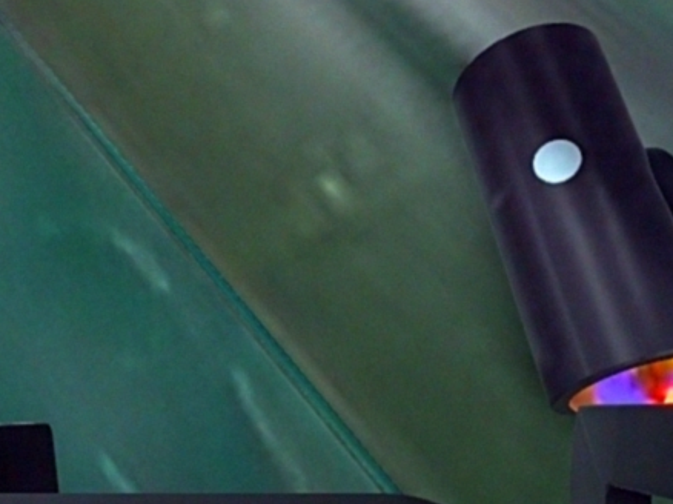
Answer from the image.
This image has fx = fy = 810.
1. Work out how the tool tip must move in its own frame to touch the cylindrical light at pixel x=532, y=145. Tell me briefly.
It's 5.3 cm right, 3.8 cm up and 10.6 cm forward.
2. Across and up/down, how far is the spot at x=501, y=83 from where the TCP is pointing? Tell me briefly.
The offset is 4.7 cm right and 5.3 cm up.
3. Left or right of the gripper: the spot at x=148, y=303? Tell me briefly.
Left, I think.
